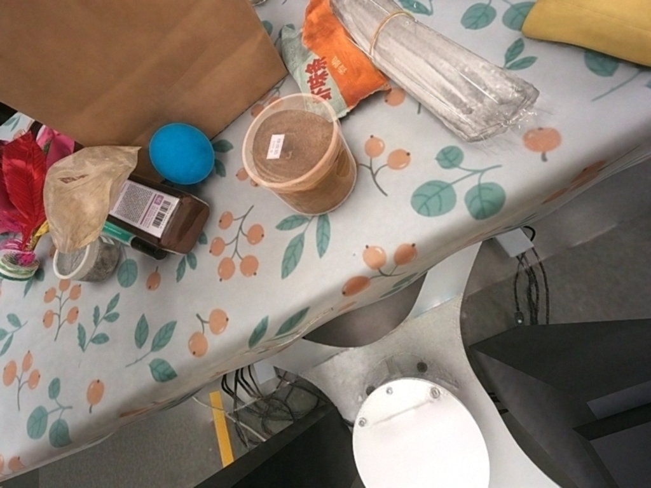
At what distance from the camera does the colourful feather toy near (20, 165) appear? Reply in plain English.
The colourful feather toy near (20, 165) sits about 32 cm away.
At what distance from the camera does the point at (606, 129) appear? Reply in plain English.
The point at (606, 129) sits about 21 cm away.
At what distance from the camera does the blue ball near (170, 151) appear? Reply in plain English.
The blue ball near (170, 151) sits about 28 cm away.
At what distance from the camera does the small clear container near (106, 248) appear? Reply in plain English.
The small clear container near (106, 248) sits about 34 cm away.
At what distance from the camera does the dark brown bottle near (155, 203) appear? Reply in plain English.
The dark brown bottle near (155, 203) sits about 29 cm away.
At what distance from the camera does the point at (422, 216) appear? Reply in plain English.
The point at (422, 216) sits about 24 cm away.
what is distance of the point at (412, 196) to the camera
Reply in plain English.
Looks like 25 cm.
